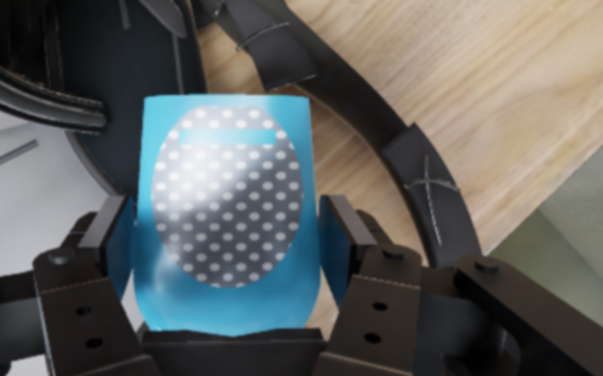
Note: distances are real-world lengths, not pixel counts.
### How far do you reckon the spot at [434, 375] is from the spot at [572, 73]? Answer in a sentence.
The direct distance between the spot at [434, 375] and the spot at [572, 73] works out to 50.8cm.

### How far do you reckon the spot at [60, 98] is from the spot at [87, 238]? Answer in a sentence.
The direct distance between the spot at [60, 98] and the spot at [87, 238] works out to 8.5cm.

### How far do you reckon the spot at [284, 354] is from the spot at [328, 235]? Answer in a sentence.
The direct distance between the spot at [284, 354] and the spot at [328, 235] works out to 6.6cm.

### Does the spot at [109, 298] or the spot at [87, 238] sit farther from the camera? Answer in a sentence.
Between the spot at [109, 298] and the spot at [87, 238], the object deeper in the scene is the spot at [87, 238].

